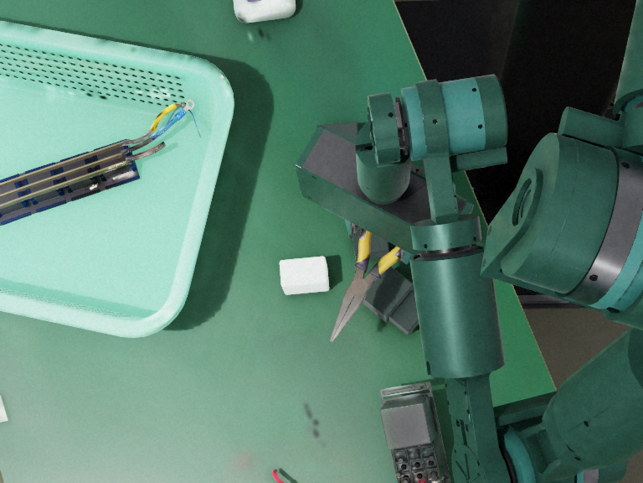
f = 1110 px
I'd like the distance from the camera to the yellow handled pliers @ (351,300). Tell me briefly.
Estimated at 1.10m.
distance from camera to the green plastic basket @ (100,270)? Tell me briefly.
It's roughly 1.25m from the lens.
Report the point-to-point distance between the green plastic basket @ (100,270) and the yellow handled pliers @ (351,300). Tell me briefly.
I get 0.32m.
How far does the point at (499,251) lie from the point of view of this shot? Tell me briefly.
About 0.56m.
